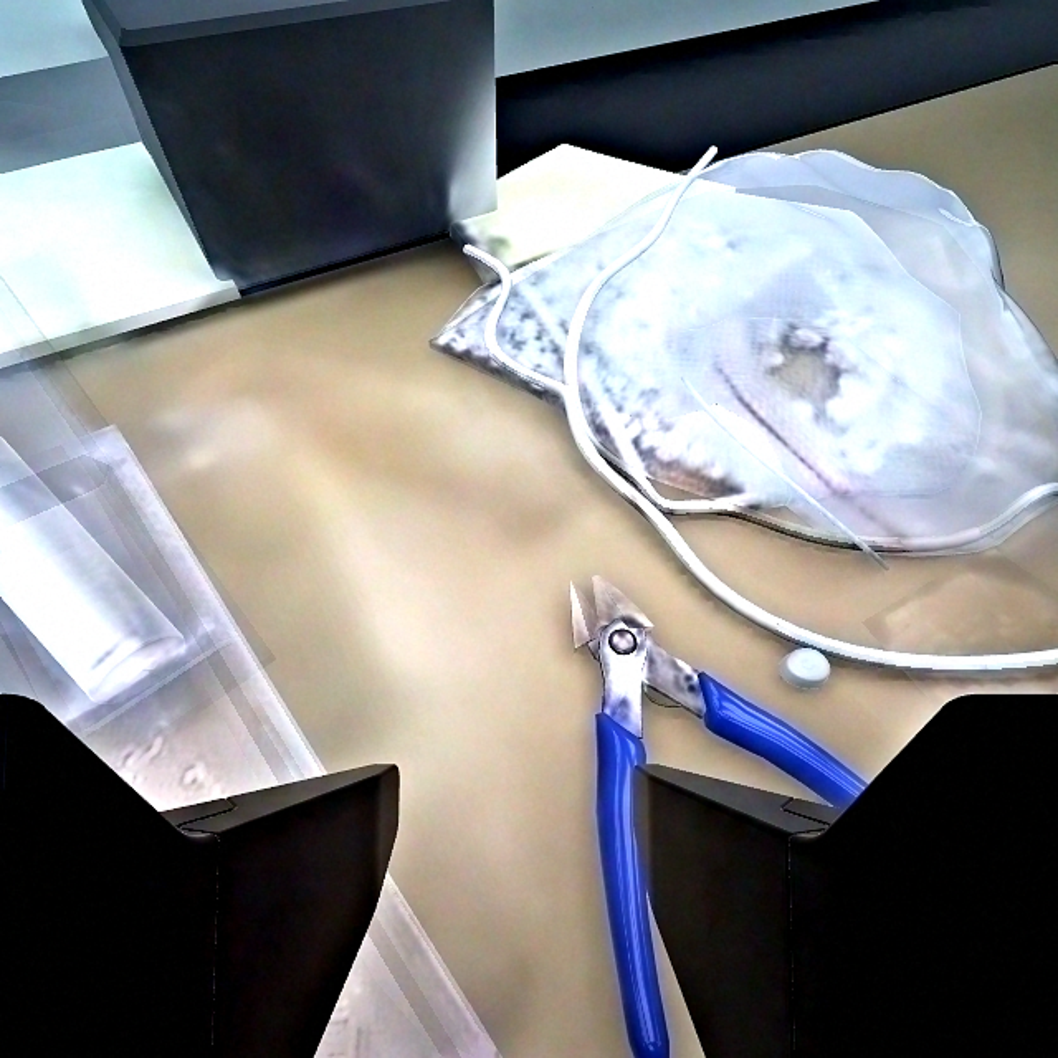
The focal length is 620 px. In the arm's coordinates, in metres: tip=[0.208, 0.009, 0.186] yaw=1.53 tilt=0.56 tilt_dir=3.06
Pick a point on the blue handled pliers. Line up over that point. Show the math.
Blue handled pliers: at (799, 757)
Where the gripper would land: (513, 876)
Error right in the picture ≈ 0.087 m
Error up in the picture ≈ 0.031 m
Picture right, in the arm's axes = (cos(yaw), sin(yaw)) = (cos(1.53), sin(1.53)) = (0.041, 0.999)
Picture up, in the arm's axes = (-sin(yaw), cos(yaw)) = (-0.999, 0.041)
Move = error right * picture right + error up * picture up = 0.087 * (0.041, 0.999) + 0.031 * (-0.999, 0.041) = (-0.027, 0.088) m
Target = tip + move = (0.208, 0.009) + (-0.027, 0.088) = (0.181, 0.097) m
Distance to move = sqrt((-0.027)^2 + 0.088^2) = 0.092 m
Lined up already (within 0.02 m)? 0.092 >= 0.02, so no
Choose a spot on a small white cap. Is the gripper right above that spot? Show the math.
Small white cap: at (804, 671)
Where the gripper would land: (513, 876)
Error right in the picture ≈ 0.099 m
Error up in the picture ≈ 0.060 m
Picture right, in the arm's axes = (cos(yaw), sin(yaw)) = (cos(1.53), sin(1.53)) = (0.041, 0.999)
Picture up, in the arm's axes = (-sin(yaw), cos(yaw)) = (-0.999, 0.041)
Move = error right * picture right + error up * picture up = 0.099 * (0.041, 0.999) + 0.060 * (-0.999, 0.041) = (-0.056, 0.101) m
Target = tip + move = (0.208, 0.009) + (-0.056, 0.101) = (0.152, 0.110) m
Distance to move = sqrt((-0.056)^2 + 0.101^2) = 0.115 m
Lined up (within 0.02 m)? 0.115 >= 0.02, so no
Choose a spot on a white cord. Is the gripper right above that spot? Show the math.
White cord: at (653, 509)
Where the gripper would land: (513, 876)
Error right in the picture ≈ 0.054 m
Error up in the picture ≈ 0.126 m
Picture right, in the arm's axes = (cos(yaw), sin(yaw)) = (cos(1.53), sin(1.53)) = (0.041, 0.999)
Picture up, in the arm's axes = (-sin(yaw), cos(yaw)) = (-0.999, 0.041)
Move = error right * picture right + error up * picture up = 0.054 * (0.041, 0.999) + 0.126 * (-0.999, 0.041) = (-0.124, 0.059) m
Target = tip + move = (0.208, 0.009) + (-0.124, 0.059) = (0.084, 0.068) m
Distance to move = sqrt((-0.124)^2 + 0.059^2) = 0.137 m
Lined up (within 0.02 m)? 0.137 >= 0.02, so no
